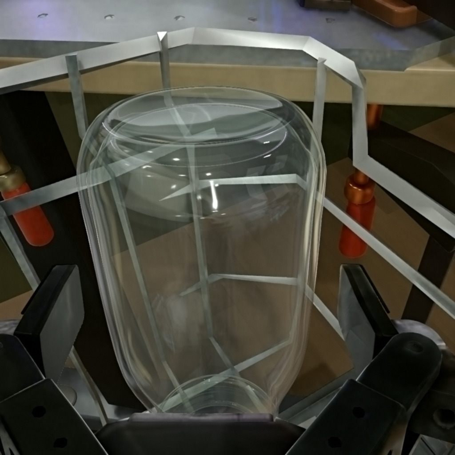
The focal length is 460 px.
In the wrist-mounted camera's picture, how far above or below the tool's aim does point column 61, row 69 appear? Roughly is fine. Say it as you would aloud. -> three inches up
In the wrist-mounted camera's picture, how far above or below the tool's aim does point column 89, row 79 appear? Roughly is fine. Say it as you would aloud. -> two inches up
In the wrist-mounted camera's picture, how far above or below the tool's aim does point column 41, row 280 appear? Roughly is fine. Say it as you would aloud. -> seven inches down
